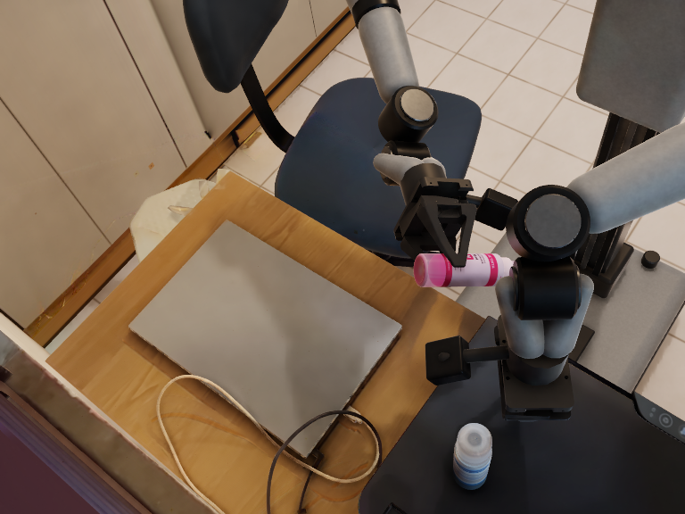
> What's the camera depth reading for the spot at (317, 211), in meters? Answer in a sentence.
The camera is separated from the spot at (317, 211) by 1.570 meters.
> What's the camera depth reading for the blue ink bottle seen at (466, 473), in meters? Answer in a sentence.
The image puts the blue ink bottle seen at (466, 473) at a depth of 0.702 meters.
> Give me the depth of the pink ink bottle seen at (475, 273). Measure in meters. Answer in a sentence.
The pink ink bottle seen at (475, 273) is at a depth of 0.765 meters.
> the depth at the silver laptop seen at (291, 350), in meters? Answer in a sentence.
The range from the camera to the silver laptop seen at (291, 350) is 1.048 meters.
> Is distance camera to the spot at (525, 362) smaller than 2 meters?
Yes.
